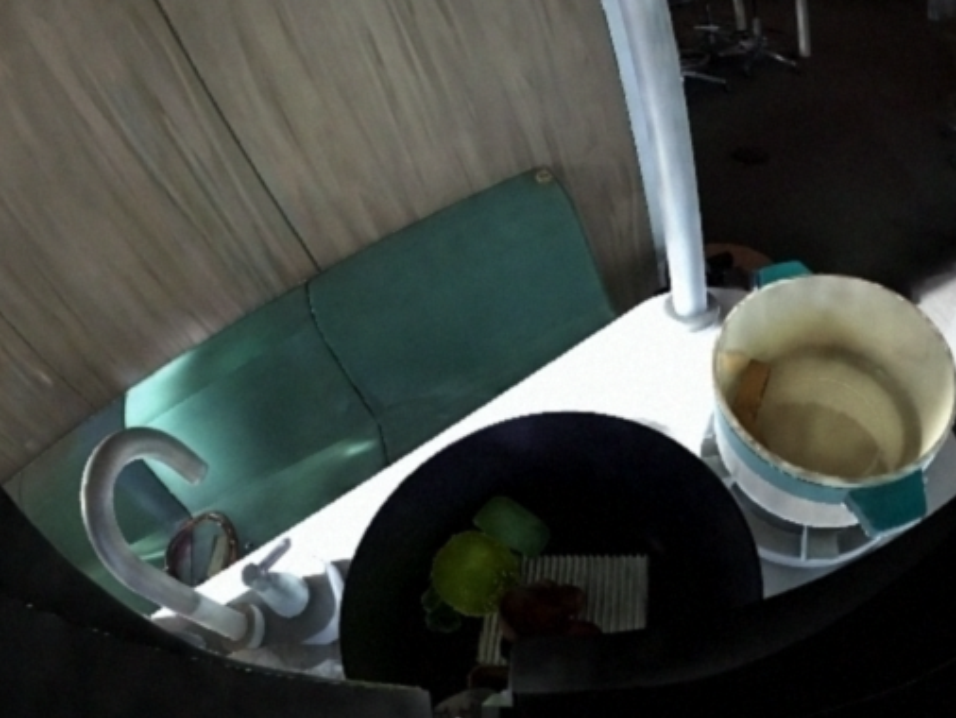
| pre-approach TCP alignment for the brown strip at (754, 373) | Right: 0.139 meters, up: 0.035 meters. |
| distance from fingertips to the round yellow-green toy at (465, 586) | 0.147 meters. |
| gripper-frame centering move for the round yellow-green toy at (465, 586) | Left: 0.015 meters, down: 0.054 meters. |
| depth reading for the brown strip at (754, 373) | 0.266 meters. |
